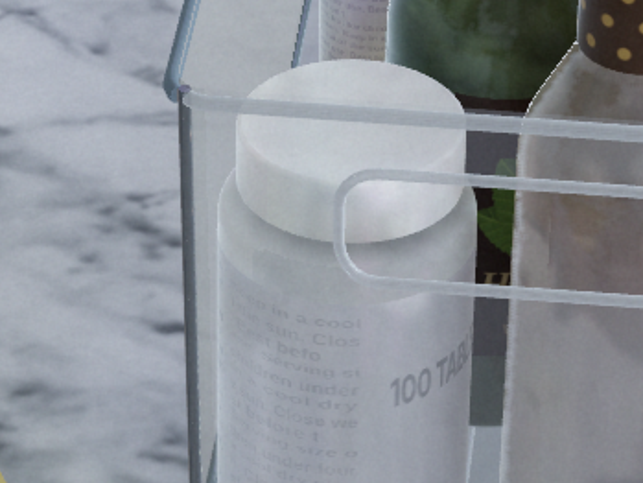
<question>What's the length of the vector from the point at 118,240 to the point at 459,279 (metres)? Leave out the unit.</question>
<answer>0.158</answer>
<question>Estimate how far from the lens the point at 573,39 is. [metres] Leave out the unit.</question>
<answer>0.907</answer>
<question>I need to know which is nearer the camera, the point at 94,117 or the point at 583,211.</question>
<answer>point at 583,211</answer>
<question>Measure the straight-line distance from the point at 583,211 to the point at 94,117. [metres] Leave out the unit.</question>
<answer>0.234</answer>
